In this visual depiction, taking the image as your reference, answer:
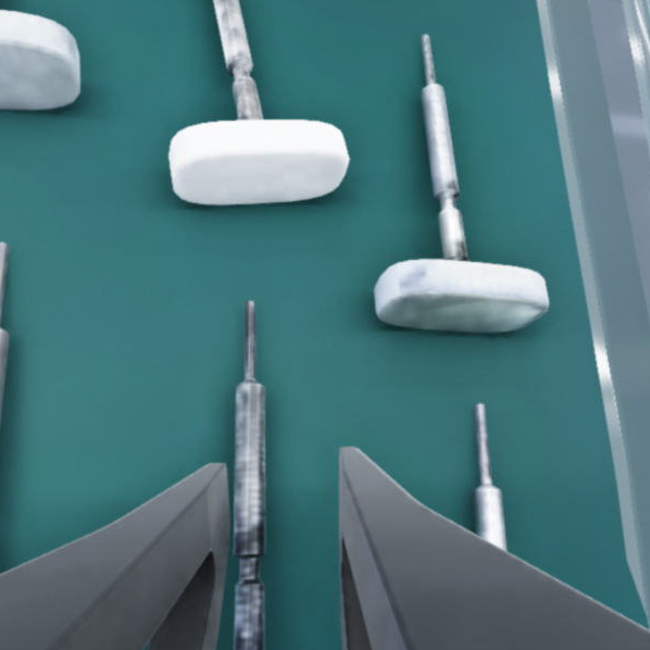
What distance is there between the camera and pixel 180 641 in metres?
0.085

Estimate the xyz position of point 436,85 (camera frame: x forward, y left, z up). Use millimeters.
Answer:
(157, -28, 60)

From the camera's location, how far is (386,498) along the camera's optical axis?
7.0 cm

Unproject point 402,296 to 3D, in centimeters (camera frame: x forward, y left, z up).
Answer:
(12.6, -1.6, 0.6)

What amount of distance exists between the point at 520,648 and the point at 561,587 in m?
0.010

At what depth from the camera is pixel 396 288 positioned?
12.7 cm

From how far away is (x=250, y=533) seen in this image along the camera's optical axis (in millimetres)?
113

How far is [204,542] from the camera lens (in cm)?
8.5

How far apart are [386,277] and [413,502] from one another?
0.069 meters

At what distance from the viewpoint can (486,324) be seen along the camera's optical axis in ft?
0.462

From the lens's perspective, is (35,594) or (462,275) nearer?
(35,594)

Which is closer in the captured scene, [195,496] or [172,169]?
[195,496]

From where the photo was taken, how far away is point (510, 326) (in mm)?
143

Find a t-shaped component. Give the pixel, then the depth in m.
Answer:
(249, 170), 0.128 m

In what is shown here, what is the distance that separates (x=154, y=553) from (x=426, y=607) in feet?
0.106

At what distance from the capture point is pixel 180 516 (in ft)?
0.240

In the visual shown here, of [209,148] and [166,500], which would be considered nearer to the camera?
[166,500]
